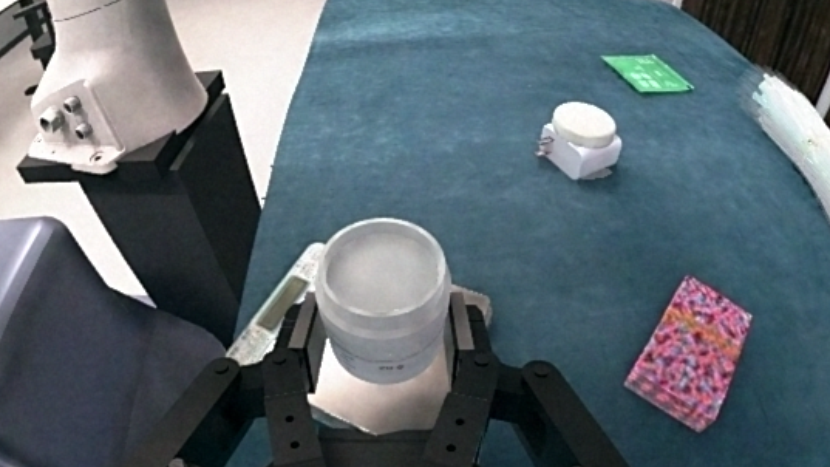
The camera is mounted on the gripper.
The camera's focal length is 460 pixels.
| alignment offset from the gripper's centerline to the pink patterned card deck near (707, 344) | 0.19 meters right; 0.05 meters down |
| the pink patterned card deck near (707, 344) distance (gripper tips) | 0.20 meters |
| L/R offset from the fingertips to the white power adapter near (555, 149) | 0.13 meters right |
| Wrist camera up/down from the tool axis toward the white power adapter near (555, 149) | up |
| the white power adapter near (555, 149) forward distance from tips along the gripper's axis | 0.21 meters |
